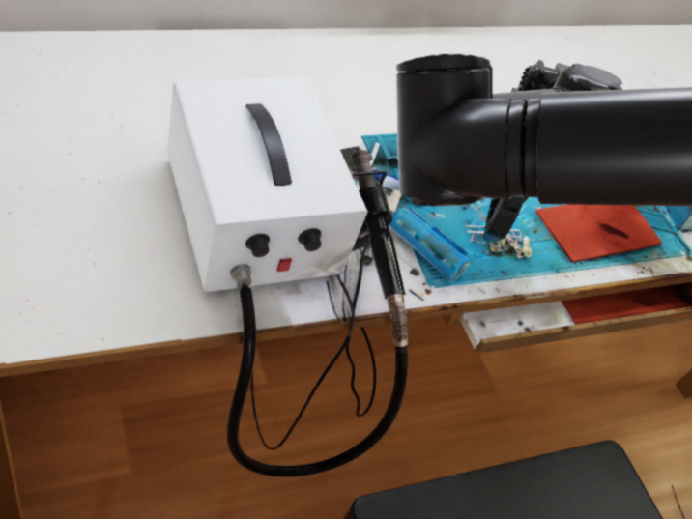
What's the depth of the hot air station near <237, 198> in this frame?
[1] 24 inches
[2] 35 inches
[3] 50 inches
Answer: [2]
Now determine: the black heat gun hose near <396, 317> or the point at <481, 232>, which is farther from the camera?
[1] the black heat gun hose near <396, 317>
[2] the point at <481, 232>
Answer: [2]
The red mat near <607, 228> is how far from the camera?
[1] 103 inches
[2] 48 inches
Answer: [2]
Which is closer: the point at <286, 205>, the point at <463, 244>?
[1] the point at <286, 205>
[2] the point at <463, 244>
Answer: [1]
What's the distance to the point at <250, 279> from the camera position?
[1] 64 inches
[2] 36 inches
Answer: [2]
